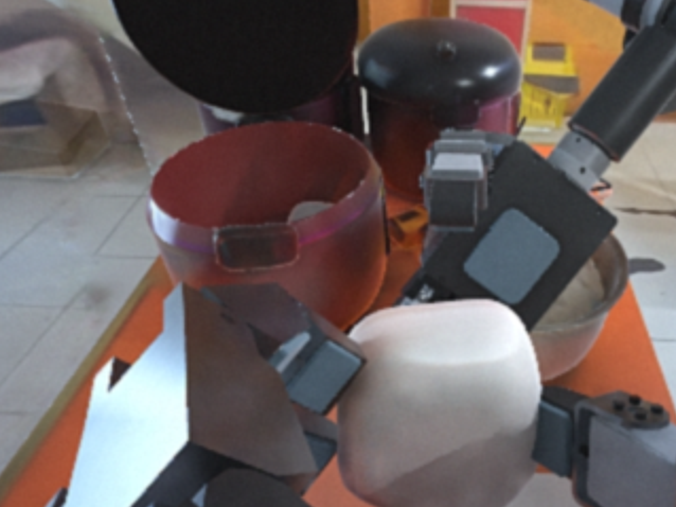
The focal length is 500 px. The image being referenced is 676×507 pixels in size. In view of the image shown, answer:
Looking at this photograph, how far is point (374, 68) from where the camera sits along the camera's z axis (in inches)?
29.48

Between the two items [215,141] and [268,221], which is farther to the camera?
[268,221]

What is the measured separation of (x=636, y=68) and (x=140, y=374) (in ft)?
1.18

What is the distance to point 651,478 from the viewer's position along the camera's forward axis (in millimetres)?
126

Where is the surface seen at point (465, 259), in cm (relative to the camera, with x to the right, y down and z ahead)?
(10.0, 0.3, 36.5)

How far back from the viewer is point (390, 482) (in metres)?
0.18

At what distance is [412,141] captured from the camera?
2.579ft

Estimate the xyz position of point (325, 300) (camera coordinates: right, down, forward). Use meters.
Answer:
(-0.003, 0.050, 0.593)

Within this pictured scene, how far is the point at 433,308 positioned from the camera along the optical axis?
0.19 metres

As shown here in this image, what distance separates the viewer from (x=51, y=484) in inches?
22.57

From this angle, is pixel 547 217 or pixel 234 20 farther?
pixel 234 20

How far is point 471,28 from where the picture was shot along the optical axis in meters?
0.76

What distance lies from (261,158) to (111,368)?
63.4 cm

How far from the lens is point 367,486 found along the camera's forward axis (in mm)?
182

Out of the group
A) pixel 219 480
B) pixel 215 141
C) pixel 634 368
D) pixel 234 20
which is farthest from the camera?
pixel 215 141

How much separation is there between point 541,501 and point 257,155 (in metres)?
0.55

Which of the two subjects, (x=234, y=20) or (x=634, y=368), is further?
(x=234, y=20)

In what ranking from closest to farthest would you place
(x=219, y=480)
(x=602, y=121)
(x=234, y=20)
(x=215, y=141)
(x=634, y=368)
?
(x=219, y=480)
(x=602, y=121)
(x=634, y=368)
(x=234, y=20)
(x=215, y=141)

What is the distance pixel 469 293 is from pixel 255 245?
0.747 ft

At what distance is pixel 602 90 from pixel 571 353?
11.68 inches

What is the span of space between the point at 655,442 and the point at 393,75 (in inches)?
26.58

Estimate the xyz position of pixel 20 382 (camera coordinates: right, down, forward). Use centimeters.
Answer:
(-90.2, 37.9, 181.9)

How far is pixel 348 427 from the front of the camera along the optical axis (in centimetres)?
17.5
